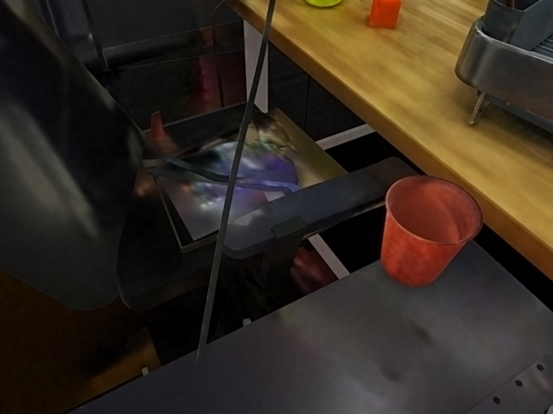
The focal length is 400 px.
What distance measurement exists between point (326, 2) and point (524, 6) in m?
0.398

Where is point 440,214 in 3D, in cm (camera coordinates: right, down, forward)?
(15.6, 0.7, 38.6)

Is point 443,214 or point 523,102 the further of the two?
point 523,102

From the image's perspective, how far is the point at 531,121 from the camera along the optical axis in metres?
0.517

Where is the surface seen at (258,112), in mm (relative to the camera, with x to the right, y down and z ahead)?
(-40, -213, 915)

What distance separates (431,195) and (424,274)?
0.245 ft

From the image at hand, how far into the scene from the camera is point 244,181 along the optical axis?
0.659 meters

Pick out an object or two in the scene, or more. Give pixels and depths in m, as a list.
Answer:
- red cup (418,219): 0.402 m

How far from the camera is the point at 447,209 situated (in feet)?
1.241

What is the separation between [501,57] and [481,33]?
0.133ft

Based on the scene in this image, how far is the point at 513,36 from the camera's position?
48.9 cm

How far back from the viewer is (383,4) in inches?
29.79

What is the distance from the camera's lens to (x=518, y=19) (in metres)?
0.470

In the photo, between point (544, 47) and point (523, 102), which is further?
point (544, 47)

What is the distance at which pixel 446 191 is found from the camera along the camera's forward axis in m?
0.371

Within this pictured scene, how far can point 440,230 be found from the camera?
1.291ft

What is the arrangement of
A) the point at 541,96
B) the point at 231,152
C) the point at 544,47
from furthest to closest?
the point at 231,152 → the point at 544,47 → the point at 541,96

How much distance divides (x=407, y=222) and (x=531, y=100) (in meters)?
0.246
